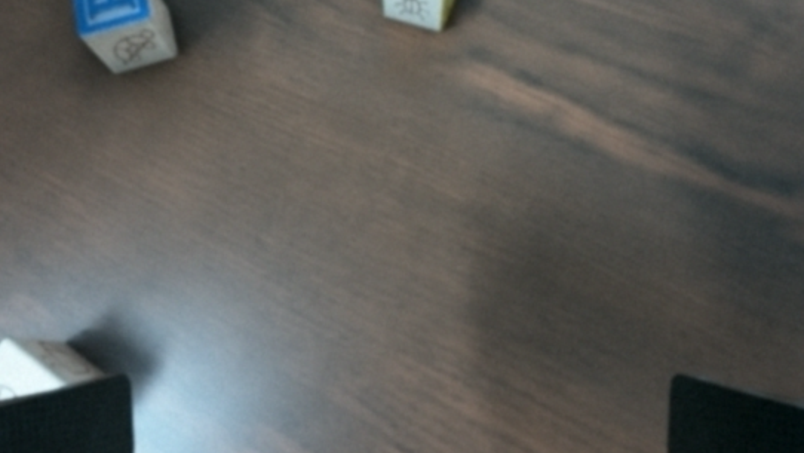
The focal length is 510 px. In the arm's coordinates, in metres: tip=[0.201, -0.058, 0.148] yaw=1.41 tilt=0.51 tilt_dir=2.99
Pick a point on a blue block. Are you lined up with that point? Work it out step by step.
Blue block: pixel (140, 34)
Where the gripper would land: (406, 396)
Error right in the image ≈ -0.117 m
Error up in the image ≈ 0.146 m
Image right, in the arm's axes = (cos(yaw), sin(yaw)) = (cos(1.41), sin(1.41)) = (0.160, 0.987)
Image up, in the arm's axes = (-sin(yaw), cos(yaw)) = (-0.987, 0.160)
Move = error right · image right + error up · image up = -0.117 · (0.160, 0.987) + 0.146 · (-0.987, 0.160) = (-0.163, -0.092) m
New position = tip + move = (0.201, -0.058) + (-0.163, -0.092) = (0.038, -0.150) m
Distance to move = √((-0.163)² + (-0.092)²) = 0.187 m
Lined up (within 0.02 m)? 0.187 ≥ 0.02, so no
